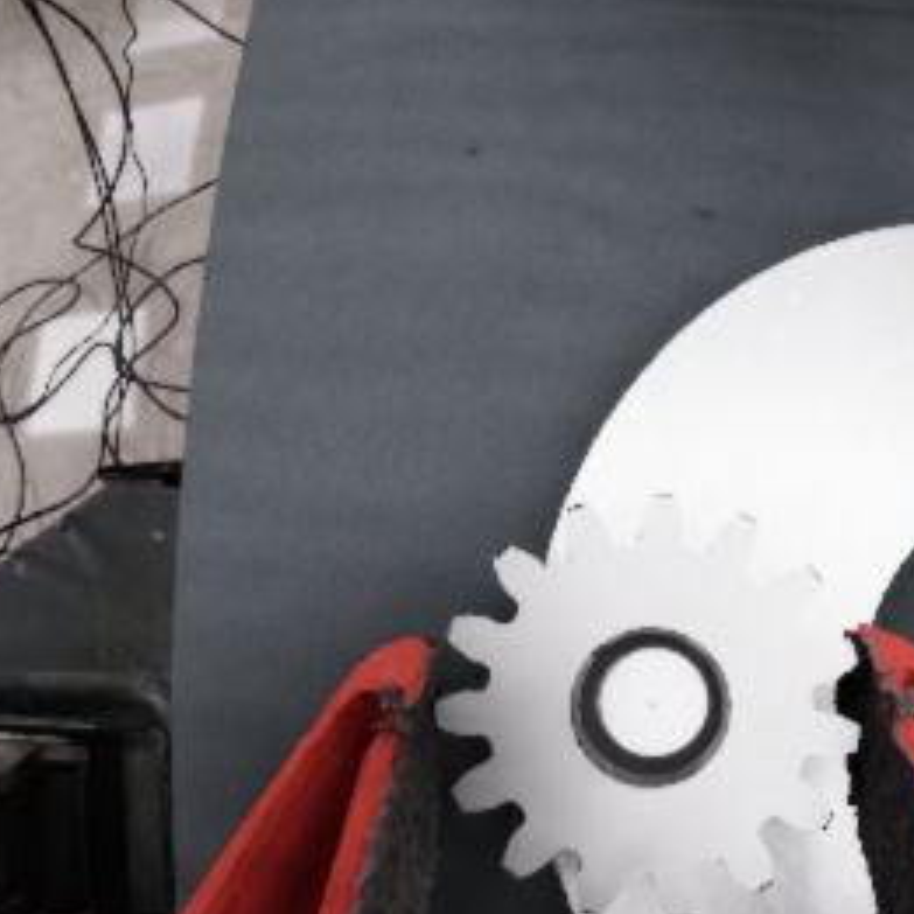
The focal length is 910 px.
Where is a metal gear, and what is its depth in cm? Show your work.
Position in the image: (541, 660)
Edges: (431, 707), (811, 707)
Apparent size = 811 - 431 = 380 px
Physical size ≈ 3.7 cm
Depth = focal length * physical size / apparent size = 910 * 3.7 / 380 = 8.9 cm
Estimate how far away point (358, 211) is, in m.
0.137
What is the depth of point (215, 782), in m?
0.121
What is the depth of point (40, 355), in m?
1.116
